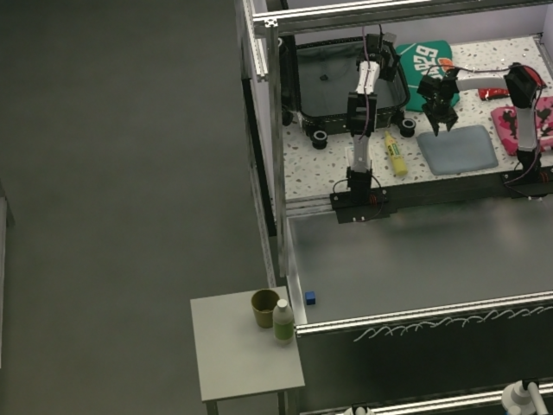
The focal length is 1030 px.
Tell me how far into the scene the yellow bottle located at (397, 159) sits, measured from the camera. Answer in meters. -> 3.65
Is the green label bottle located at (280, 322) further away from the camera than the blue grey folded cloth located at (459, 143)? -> no
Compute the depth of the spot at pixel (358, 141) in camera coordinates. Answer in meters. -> 3.32
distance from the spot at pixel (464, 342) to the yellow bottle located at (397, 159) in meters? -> 0.90
